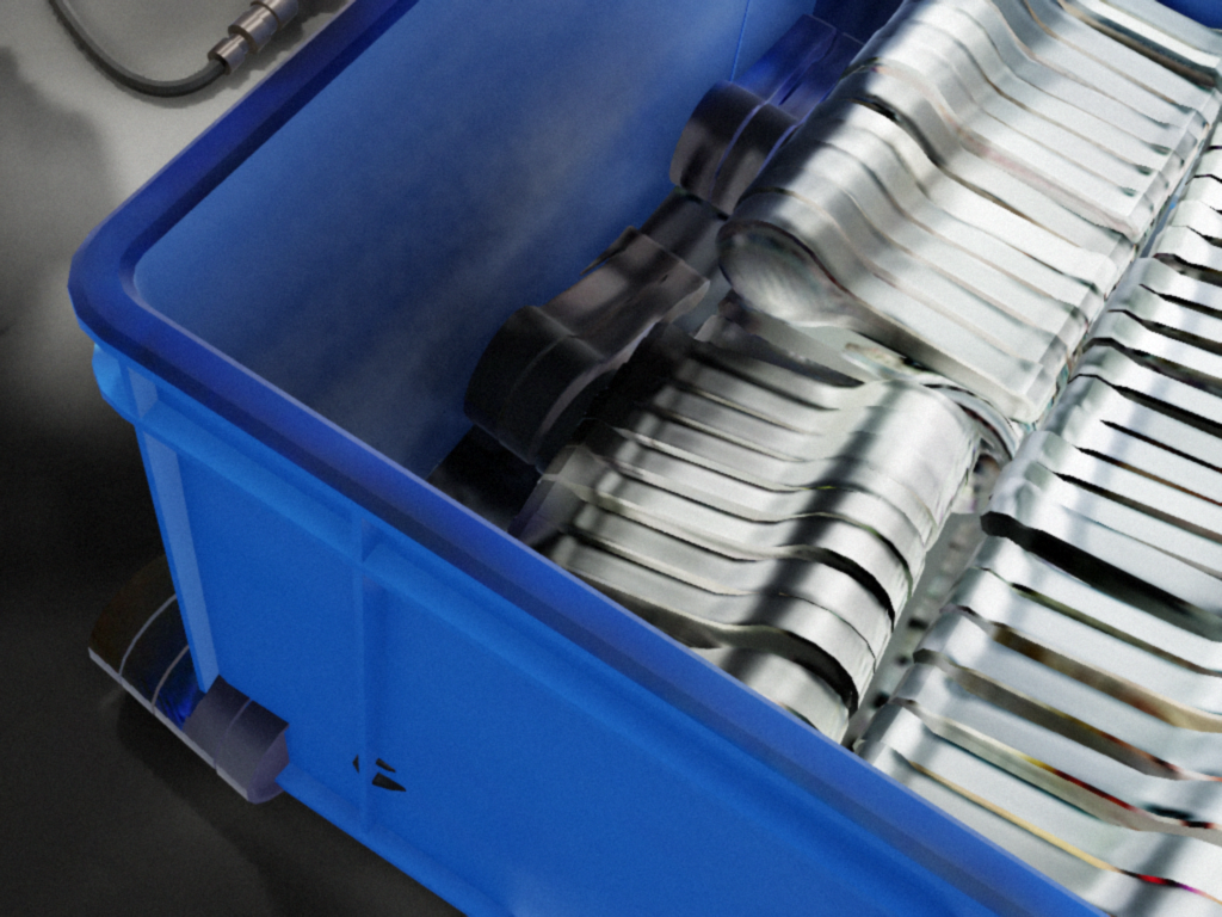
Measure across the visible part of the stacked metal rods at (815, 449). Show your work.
Actual span ≈ 14.1 cm
Endpoints: (627, 361), (950, 513)
Span in the image = √((950 − 627)² + (513 − 361)²) = 357 px
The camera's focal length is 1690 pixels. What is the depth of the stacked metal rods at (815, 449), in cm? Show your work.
Depth = focal length × actual span / span in the image = 1690 × 14.1 / 357 = 66.7 cm
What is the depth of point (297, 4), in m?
0.86
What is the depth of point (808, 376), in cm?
68.3
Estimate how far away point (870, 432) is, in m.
0.65
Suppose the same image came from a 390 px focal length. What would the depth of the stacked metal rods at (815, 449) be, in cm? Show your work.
Depth = focal length × actual span / span in the image = 390 × 14.1 / 357 = 15.4 cm
